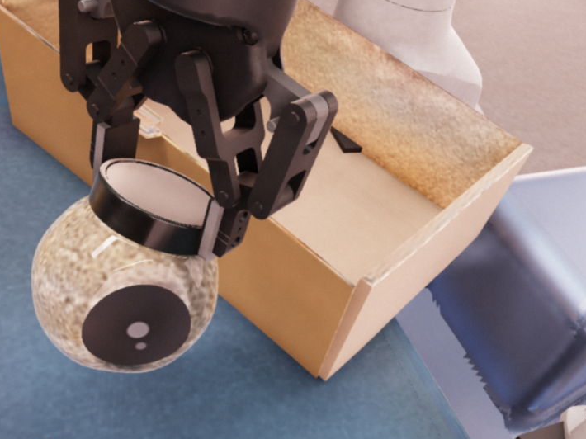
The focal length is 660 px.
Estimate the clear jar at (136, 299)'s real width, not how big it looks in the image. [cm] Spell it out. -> nine centimetres
